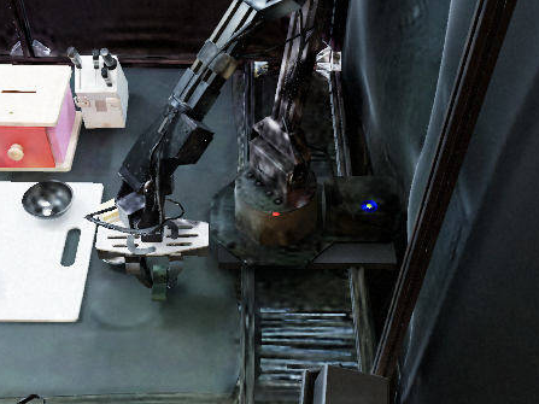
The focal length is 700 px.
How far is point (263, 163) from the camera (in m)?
1.010
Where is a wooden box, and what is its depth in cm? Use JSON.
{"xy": [40, 101], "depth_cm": 113.7}
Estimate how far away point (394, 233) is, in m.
1.078
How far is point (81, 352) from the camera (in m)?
0.968
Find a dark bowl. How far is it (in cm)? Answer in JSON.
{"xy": [51, 200], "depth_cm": 113.4}
